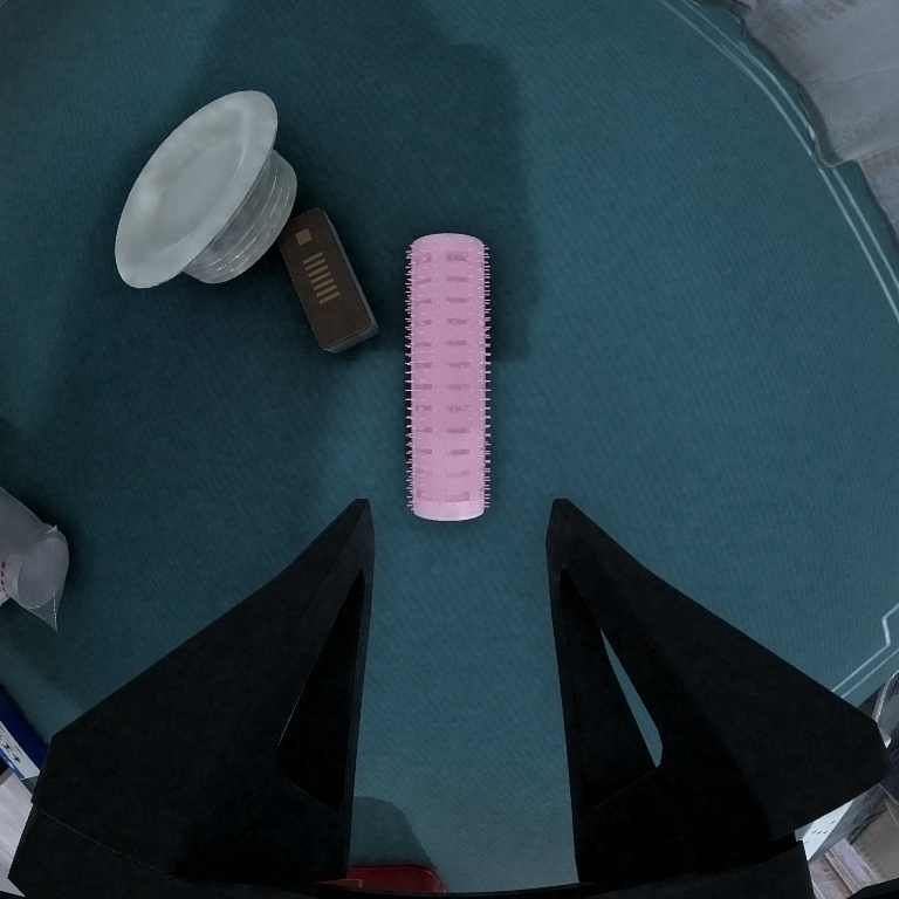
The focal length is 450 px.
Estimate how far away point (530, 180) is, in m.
0.124
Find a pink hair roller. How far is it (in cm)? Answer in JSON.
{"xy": [445, 255], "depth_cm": 10.9}
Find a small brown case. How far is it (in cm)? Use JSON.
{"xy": [333, 276], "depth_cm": 11.5}
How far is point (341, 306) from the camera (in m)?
0.116
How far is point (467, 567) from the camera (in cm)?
14.2
